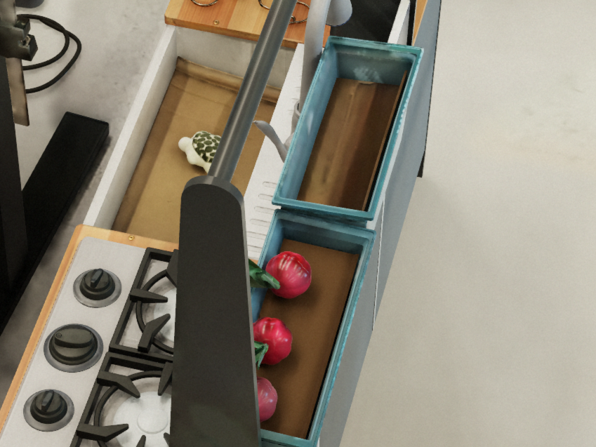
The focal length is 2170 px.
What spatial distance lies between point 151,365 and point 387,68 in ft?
1.336

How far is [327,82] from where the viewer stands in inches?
89.64

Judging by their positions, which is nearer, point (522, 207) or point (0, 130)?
point (0, 130)

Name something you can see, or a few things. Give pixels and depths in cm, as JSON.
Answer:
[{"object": "teal planter box", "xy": [359, 74], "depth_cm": 231.2}, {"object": "grey faucet spout", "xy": [334, 5], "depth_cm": 233.5}, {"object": "stove knob", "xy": [79, 350], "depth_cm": 219.1}, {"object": "red radish toy", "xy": [279, 270], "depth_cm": 206.4}]

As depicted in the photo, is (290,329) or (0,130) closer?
(290,329)

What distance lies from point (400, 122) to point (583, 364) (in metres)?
0.857

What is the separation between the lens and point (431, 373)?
293.5cm

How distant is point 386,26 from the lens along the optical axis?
8.083 ft

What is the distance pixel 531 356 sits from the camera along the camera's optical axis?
295.7cm

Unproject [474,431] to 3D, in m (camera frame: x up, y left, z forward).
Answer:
(-0.274, -0.233, 2.876)

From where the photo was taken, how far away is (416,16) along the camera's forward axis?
8.363 ft

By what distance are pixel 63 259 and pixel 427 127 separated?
904 mm

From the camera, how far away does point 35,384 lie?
217.9 centimetres

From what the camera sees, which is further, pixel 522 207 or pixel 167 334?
pixel 522 207

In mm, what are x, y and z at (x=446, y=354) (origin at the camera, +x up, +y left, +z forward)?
(-178, -201, 2956)

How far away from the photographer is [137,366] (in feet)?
7.186

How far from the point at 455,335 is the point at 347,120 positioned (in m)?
0.775

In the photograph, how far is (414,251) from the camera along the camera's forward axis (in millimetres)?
3071
